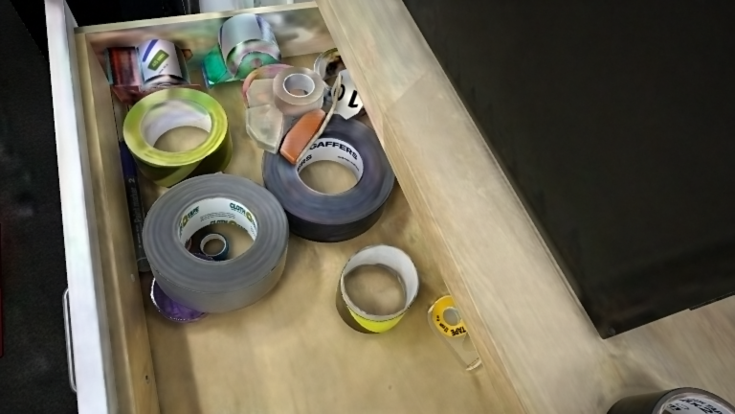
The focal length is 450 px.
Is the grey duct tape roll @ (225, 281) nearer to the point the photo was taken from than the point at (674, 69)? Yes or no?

No.

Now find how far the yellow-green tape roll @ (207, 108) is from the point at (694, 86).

474 mm.

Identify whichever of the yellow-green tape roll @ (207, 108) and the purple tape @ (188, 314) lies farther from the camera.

The yellow-green tape roll.

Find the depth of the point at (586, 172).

329 mm.

